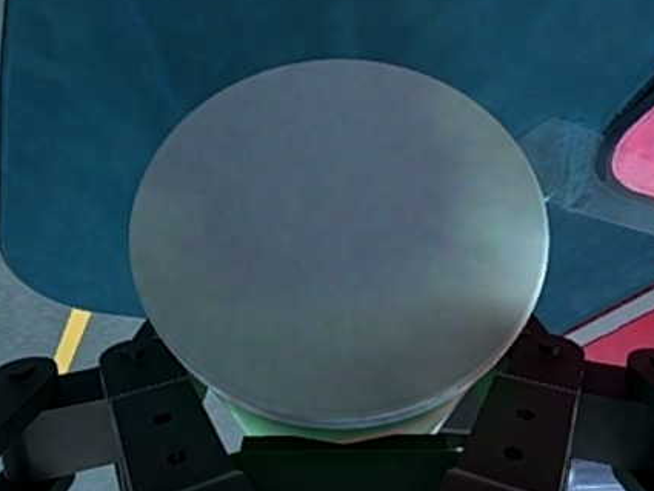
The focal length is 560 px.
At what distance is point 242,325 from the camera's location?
82mm

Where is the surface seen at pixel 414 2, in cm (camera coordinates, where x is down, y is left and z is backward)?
(-9.9, -3.5, -22.2)

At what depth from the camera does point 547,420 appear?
0.261ft

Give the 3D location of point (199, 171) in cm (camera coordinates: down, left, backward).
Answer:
(-1.3, 2.2, -9.5)

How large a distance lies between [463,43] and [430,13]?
0.076ft

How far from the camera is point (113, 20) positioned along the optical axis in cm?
21.2

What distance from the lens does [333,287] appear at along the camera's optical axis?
8.4cm

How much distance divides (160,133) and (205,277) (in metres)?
0.188

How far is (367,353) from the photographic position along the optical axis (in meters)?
0.080

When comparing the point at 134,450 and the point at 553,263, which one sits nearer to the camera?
the point at 134,450

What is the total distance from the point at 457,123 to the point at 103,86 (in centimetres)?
18.5

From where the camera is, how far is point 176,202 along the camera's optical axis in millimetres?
92

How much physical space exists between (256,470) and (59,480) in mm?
48

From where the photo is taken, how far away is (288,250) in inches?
3.45

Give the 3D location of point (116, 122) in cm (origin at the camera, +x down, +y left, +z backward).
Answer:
(-5.5, 9.4, -24.8)

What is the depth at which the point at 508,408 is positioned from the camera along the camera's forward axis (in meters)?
0.082

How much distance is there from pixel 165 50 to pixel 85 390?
160 millimetres

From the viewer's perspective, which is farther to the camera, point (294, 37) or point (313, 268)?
point (294, 37)

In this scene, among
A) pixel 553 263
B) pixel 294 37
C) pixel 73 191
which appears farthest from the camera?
pixel 553 263

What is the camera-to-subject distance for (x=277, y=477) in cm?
7.9

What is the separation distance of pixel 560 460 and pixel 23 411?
0.083m

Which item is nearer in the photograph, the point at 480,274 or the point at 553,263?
the point at 480,274

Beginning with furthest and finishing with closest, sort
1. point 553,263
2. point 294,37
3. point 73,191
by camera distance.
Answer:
point 553,263 → point 73,191 → point 294,37
